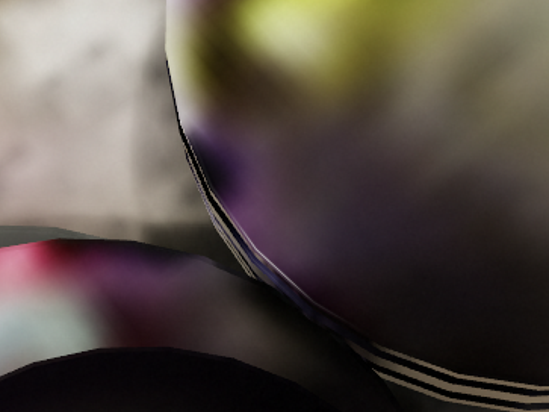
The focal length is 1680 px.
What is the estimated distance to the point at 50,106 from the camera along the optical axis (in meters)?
0.096

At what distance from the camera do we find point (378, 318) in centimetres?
8.2

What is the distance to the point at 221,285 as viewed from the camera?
0.283 feet

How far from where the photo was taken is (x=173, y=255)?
8.7 cm

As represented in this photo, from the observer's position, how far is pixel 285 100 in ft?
0.280

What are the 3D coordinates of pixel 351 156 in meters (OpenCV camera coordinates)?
(0.004, -0.002, 0.084)

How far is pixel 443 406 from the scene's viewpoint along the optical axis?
8.9 centimetres

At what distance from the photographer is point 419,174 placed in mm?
84

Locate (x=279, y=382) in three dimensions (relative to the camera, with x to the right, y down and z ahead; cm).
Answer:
(0.0, 0.9, 8.3)

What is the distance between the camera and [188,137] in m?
0.085

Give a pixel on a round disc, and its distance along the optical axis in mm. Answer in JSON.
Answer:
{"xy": [524, 102], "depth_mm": 85}
